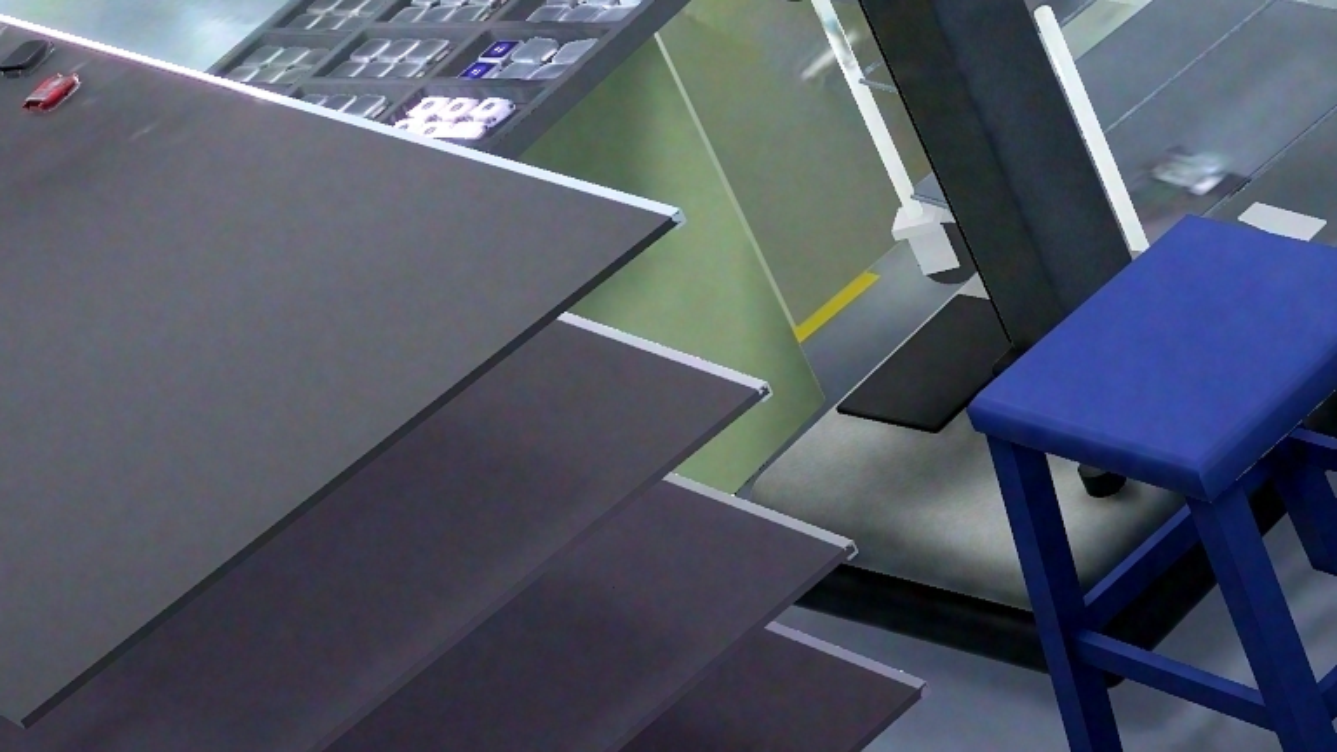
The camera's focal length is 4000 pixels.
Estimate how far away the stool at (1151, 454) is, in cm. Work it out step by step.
Physical size ≈ 39.3 cm
Endpoints: (1151, 245), (1151, 687)
Size in the image = 687 - 245 = 442 px
Depth = focal length * physical size / size in the image = 4000 * 39.3 / 442 = 355.7 cm
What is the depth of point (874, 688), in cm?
309.1
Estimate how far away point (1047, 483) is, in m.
3.536
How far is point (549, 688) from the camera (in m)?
2.999
